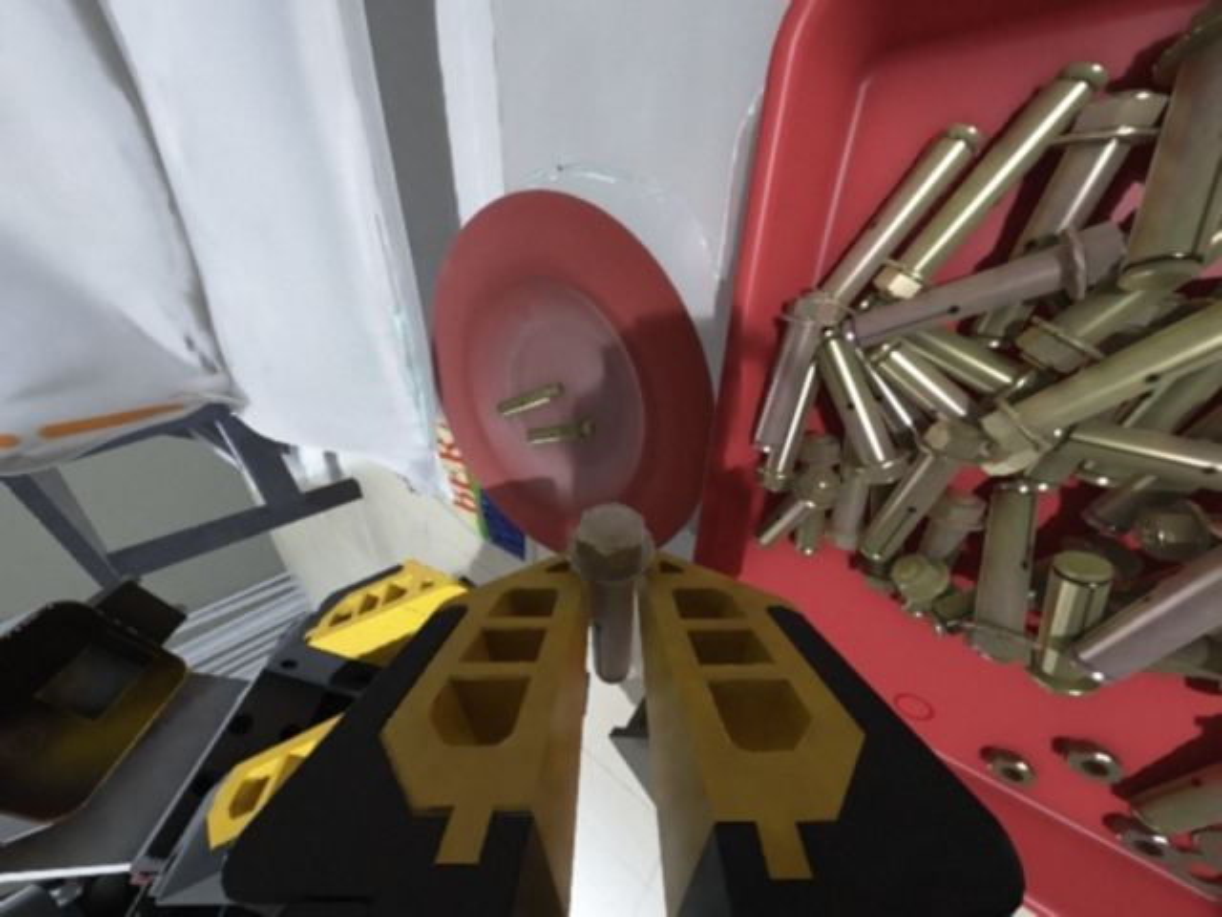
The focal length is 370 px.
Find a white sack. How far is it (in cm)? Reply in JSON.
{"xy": [312, 161], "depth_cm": 18.5}
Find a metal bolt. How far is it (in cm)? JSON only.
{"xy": [606, 560], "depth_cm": 7.2}
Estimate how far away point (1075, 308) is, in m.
0.099
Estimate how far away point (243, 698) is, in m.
0.129
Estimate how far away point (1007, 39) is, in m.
0.102
